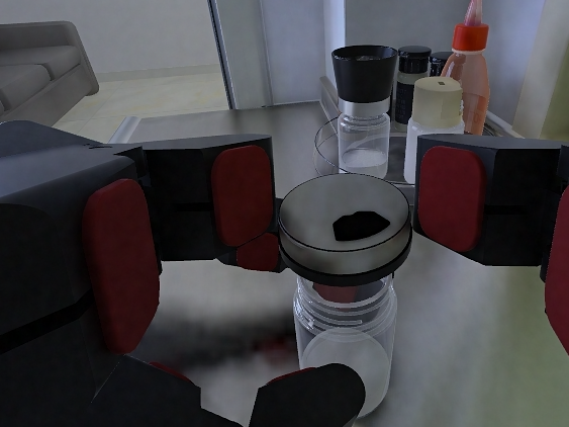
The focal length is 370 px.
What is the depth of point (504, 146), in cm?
11.4
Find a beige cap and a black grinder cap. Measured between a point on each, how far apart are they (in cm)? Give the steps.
Beige cap: at (445, 92), depth ≈ 31.9 cm
Black grinder cap: at (376, 67), depth ≈ 31.8 cm
Gap in the image plane ≈ 6.3 cm
Depth gap = 31.9 − 31.8 = 0.1 cm
Total distance = √(gap in the image plane² + depth gap²) = √(6.3² + 0.1²) = 6.3 cm
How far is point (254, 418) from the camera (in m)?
0.150
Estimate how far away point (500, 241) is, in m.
0.118
